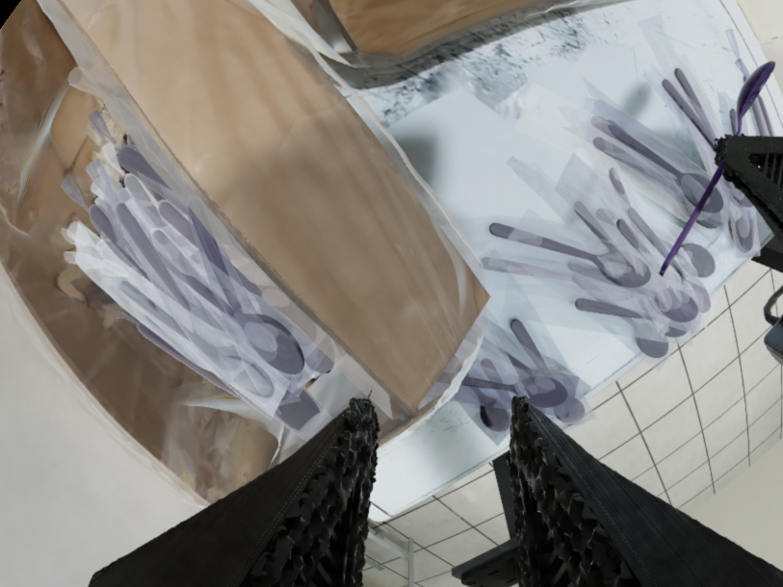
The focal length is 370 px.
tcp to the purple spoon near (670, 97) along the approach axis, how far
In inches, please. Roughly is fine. 10 in
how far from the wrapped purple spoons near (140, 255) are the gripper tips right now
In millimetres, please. 241 mm
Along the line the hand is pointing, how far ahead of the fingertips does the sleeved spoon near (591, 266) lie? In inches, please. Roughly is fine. 8 in
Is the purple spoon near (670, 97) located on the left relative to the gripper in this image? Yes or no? no
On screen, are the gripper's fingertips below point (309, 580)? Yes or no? no
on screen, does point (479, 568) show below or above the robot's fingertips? below
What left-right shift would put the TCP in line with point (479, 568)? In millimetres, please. right by 42 mm
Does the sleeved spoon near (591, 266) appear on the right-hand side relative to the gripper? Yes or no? yes
